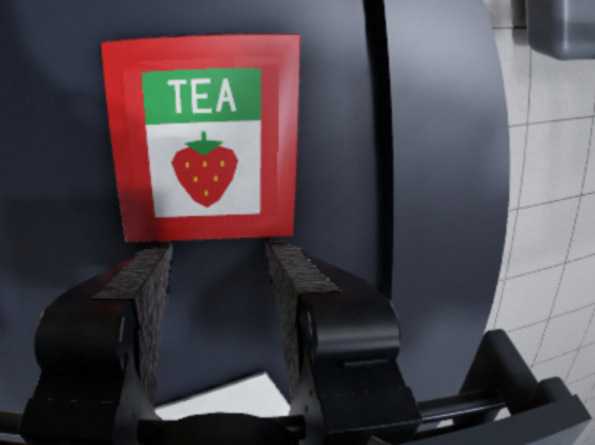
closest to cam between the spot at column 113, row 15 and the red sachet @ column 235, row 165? spot at column 113, row 15
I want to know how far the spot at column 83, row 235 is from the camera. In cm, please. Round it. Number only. 17
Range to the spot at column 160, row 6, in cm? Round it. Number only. 13
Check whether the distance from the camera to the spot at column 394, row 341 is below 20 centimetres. Yep
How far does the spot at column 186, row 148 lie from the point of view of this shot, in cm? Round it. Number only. 15
